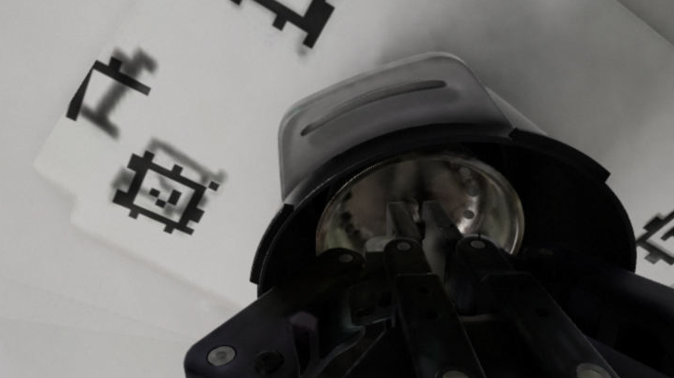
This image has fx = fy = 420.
Comparing the surface at (x=133, y=40) with the surface at (x=339, y=133), the nearer to the camera is the surface at (x=339, y=133).
The range from the camera to the surface at (x=664, y=247) is 8.6 inches.
The camera sees the surface at (x=217, y=364) at a depth of 3.3 inches.
